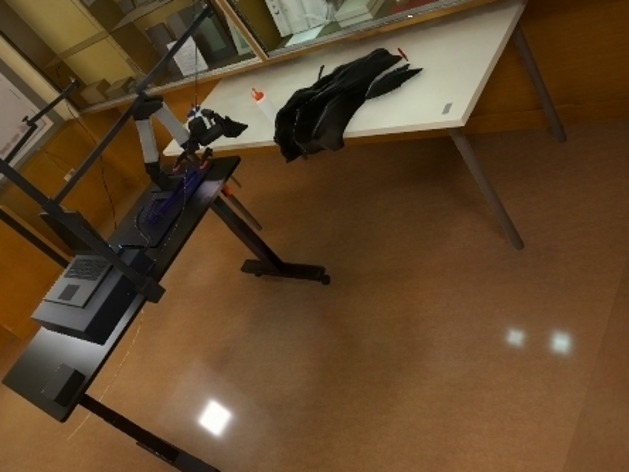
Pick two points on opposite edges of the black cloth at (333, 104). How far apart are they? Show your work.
True size: about 61.0 cm
Edges: (283, 154), (388, 52)
Size in the image = sqrt((388 - 283)^2 + (154 - 52)^2) = 146 px
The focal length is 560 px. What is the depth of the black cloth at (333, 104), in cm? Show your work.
Depth = focal length * true size / size in the image = 560 * 61.0 / 146 = 234.0 cm
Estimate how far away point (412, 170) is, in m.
2.97
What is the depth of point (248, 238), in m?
2.71
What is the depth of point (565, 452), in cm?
164.6
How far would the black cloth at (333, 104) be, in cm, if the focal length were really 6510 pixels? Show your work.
Depth = focal length * true size / size in the image = 6510 * 61.0 / 146 = 2719.9 cm
